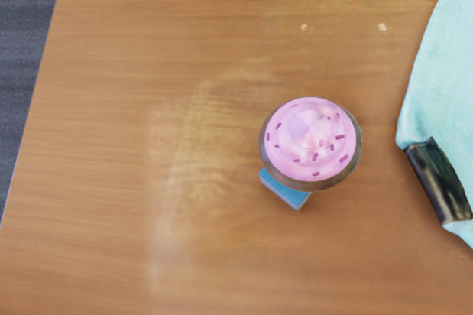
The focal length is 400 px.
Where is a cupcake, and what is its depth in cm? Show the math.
Location: (309, 136)
Edge pixels: (258, 143), (362, 143)
Span in the image = 362 - 258 = 104 px
Physical span ≈ 5.3 cm
Depth = focal length · physical span / span in the image = 400 · 5.3 / 104 = 20.4 cm
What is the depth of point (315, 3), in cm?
29.2
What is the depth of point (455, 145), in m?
0.243
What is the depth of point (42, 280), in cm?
28.9
